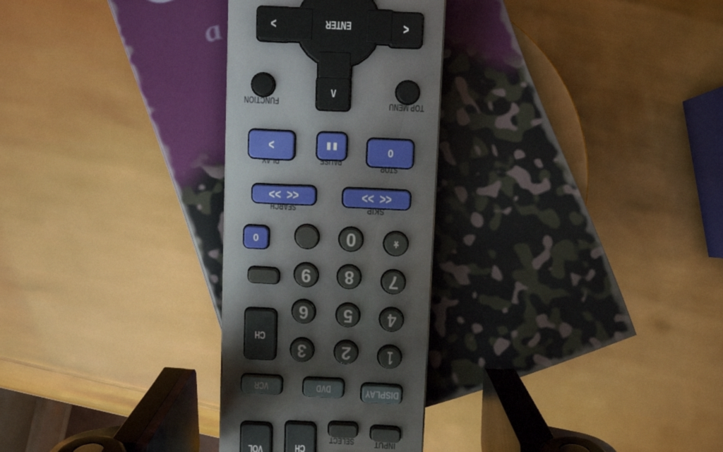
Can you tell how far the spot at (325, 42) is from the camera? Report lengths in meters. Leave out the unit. 0.15
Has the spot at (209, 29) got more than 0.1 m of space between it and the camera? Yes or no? yes
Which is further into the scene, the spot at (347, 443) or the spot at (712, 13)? spot at (712, 13)
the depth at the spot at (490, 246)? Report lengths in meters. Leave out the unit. 0.18
